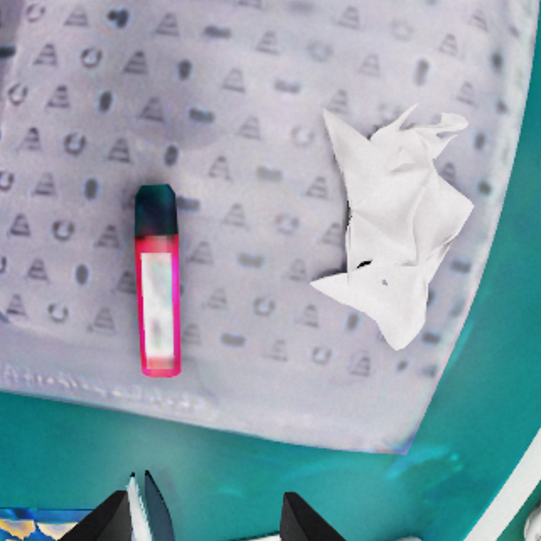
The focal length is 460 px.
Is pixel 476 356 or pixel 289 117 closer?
pixel 289 117

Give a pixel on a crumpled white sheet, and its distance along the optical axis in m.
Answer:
[380,186], 0.192 m

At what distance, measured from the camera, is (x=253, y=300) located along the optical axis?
211 mm

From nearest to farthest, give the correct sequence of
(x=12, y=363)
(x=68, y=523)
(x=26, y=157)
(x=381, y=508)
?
(x=26, y=157)
(x=12, y=363)
(x=68, y=523)
(x=381, y=508)

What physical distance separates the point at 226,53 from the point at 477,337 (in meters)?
0.203

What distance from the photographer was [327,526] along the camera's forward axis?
0.081 meters

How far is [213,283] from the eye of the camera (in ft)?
0.677

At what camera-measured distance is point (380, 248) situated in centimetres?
19.5

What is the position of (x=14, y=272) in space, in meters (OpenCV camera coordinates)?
(-0.119, -0.002, 0.191)

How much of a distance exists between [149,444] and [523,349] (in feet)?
0.776

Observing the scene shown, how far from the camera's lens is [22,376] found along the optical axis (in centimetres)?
21.0

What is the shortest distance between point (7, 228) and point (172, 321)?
89 mm

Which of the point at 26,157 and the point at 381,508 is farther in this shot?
the point at 381,508

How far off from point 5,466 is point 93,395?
9.4 centimetres

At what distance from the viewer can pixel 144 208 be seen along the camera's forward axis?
18.4cm

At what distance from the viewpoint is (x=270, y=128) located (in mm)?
194

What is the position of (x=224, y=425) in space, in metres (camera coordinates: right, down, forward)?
(-0.023, 0.081, 0.229)

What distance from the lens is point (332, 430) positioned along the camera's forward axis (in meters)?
0.237
